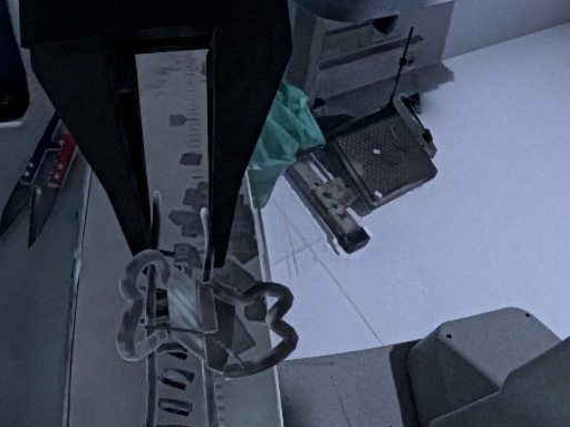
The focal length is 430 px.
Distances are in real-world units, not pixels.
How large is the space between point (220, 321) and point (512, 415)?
26.4 cm

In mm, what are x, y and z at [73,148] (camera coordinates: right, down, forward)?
(-127, -39, 237)

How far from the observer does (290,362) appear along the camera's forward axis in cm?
69.7

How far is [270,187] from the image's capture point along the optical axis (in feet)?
1.586

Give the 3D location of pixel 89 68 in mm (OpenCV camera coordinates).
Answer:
(-46, -35, 92)

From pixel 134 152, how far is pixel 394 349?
0.704 meters

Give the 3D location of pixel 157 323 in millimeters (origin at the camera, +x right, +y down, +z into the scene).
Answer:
(-40, 36, 133)

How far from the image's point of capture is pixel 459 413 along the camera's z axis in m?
0.325

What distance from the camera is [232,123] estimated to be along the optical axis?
0.367 feet

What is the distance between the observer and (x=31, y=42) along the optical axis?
0.289 feet

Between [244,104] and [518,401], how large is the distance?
0.279m

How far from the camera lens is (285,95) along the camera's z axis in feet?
1.646

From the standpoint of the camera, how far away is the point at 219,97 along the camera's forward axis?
10.7cm

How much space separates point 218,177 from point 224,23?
43 millimetres

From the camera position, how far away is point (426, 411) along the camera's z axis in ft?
2.141

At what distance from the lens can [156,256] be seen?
0.107m
